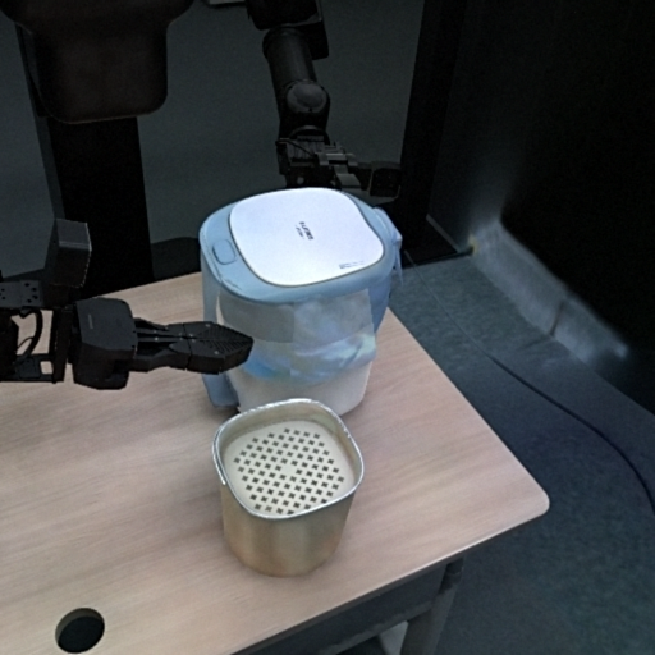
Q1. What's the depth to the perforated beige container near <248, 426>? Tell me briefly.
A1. 82.6 cm or so.

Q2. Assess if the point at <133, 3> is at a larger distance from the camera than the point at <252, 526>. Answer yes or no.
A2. Yes

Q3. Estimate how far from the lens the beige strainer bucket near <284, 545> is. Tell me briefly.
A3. That's 76.1 cm.

